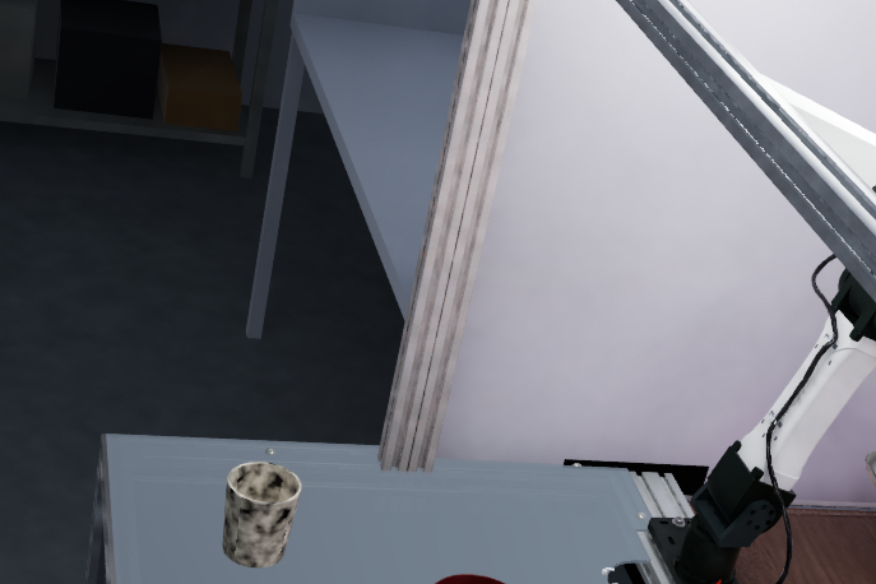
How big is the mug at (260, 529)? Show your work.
Actual size: about 10.9 cm
Edge pixels: (258, 567), (265, 461)
Size in pixels = sqrt((265 - 258)^2 + (567 - 461)^2) = 106 px
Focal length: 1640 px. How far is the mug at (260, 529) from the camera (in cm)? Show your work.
Distance from the camera = focal length * actual size / size in pixels = 1640 * 10.9 / 106 = 168.6 cm
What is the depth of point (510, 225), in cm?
180.3
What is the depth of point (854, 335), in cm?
168.4
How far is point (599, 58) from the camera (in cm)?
172.7
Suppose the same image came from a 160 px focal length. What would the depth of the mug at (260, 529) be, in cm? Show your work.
Distance from the camera = focal length * actual size / size in pixels = 160 * 10.9 / 106 = 16.5 cm
